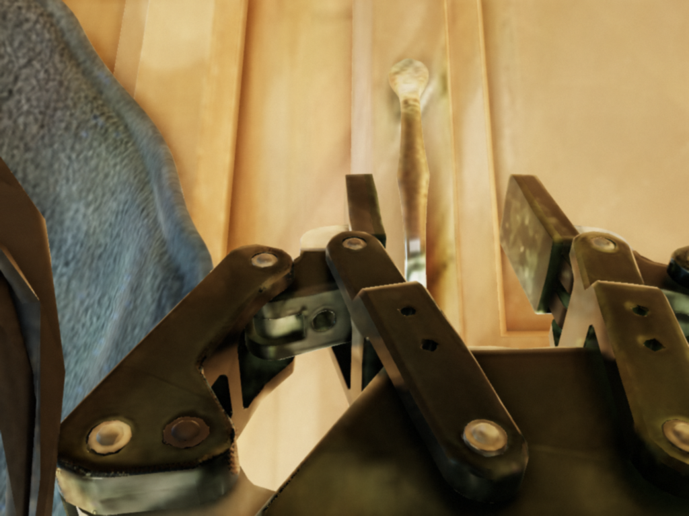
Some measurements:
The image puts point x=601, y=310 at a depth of 9.8 cm.
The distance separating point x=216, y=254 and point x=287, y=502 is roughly 16.6 cm.
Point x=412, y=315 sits 9.5 cm from the camera.
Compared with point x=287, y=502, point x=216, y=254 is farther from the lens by 15.8 cm.
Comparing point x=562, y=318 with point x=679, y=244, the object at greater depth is point x=679, y=244.
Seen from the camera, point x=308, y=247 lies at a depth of 13.1 cm.
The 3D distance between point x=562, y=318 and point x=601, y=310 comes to 3.5 cm.
